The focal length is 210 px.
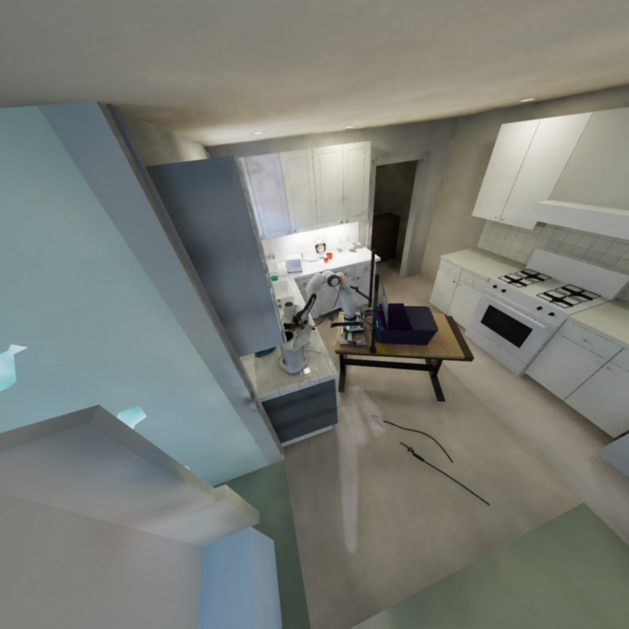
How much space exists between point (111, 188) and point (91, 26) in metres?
0.479

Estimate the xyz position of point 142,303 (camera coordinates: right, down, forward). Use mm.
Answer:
(-677, -45, 835)

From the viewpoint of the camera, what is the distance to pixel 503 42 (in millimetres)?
492

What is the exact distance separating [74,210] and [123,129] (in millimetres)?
278

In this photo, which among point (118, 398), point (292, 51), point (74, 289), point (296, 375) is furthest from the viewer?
point (296, 375)

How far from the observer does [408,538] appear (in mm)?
1544

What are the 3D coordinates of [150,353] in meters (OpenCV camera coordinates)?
(-0.753, 0.179, 0.970)

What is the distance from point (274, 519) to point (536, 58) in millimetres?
2824

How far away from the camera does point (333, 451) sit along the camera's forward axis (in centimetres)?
203.6

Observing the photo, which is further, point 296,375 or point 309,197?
point 309,197

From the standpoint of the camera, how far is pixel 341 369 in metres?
2.638

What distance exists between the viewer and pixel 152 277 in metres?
0.792

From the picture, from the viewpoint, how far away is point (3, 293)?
27.23 inches

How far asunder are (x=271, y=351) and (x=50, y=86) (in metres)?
1.669

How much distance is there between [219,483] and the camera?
1915 millimetres

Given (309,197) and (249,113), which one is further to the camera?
(309,197)

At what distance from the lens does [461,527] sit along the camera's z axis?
5.113 ft

